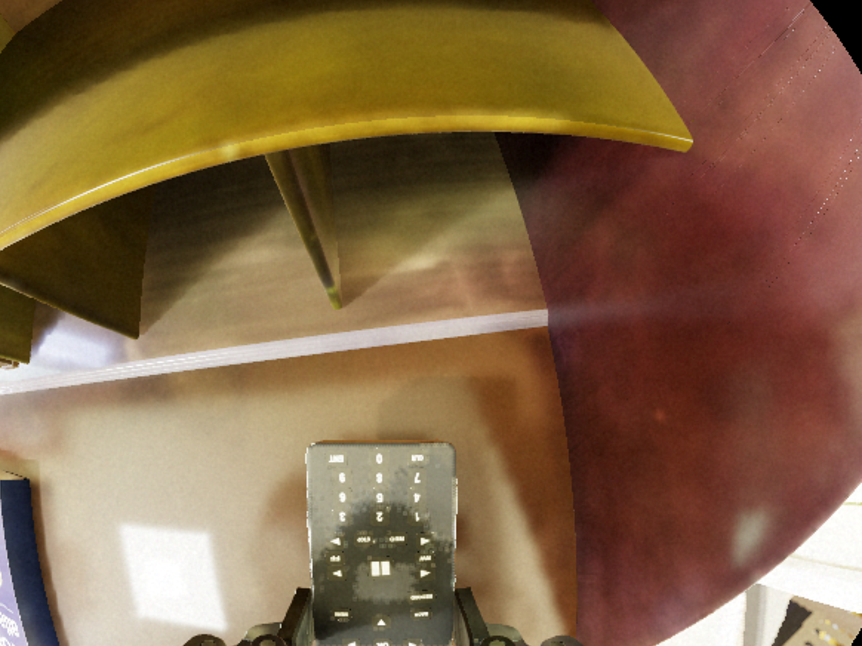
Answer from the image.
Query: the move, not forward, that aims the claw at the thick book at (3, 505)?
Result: Needs 26.9 centimetres left and 0.0 centimetres up to point at the thick book.
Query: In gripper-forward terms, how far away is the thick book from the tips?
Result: Close to 1.2 centimetres.
